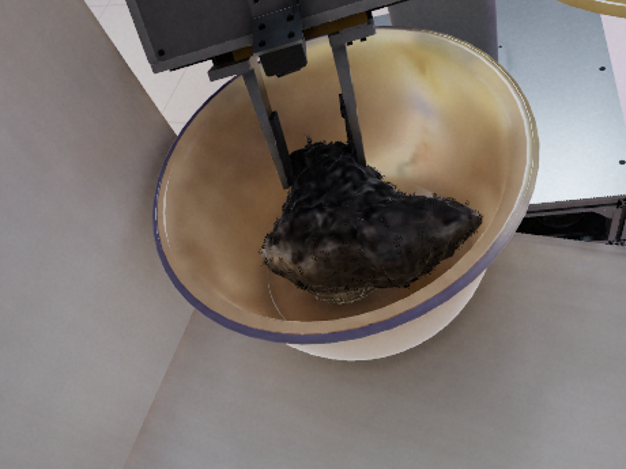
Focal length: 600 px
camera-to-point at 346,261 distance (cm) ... 36.9
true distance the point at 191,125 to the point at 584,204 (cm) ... 76.3
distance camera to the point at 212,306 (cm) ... 33.3
